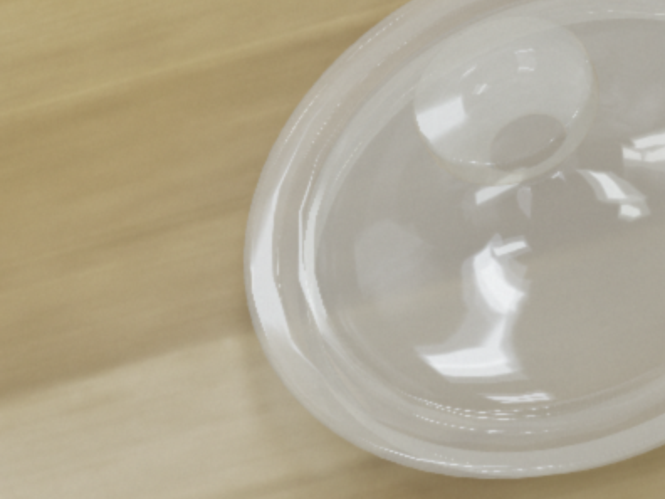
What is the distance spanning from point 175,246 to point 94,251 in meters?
0.01

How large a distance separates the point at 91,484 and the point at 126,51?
0.08 m

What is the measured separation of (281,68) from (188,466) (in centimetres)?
7.2

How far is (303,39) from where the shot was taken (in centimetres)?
65.1

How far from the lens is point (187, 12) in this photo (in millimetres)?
662

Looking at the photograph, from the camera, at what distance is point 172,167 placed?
64.4cm

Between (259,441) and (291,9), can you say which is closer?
(259,441)

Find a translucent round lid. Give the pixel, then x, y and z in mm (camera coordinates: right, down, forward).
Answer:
(464, 246), at (18, 0, 594)

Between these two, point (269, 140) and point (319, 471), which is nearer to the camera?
point (319, 471)

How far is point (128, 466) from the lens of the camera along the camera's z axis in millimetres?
614

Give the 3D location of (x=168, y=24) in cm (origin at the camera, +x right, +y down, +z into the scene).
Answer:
(-2.6, -3.5, 66.2)

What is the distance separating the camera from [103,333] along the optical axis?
2.066 feet

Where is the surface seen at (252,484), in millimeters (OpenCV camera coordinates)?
(-11, 34, 604)

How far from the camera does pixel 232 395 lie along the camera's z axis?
615 millimetres

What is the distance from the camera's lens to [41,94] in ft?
2.17

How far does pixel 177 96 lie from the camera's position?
0.65 metres

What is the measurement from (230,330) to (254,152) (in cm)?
3.3
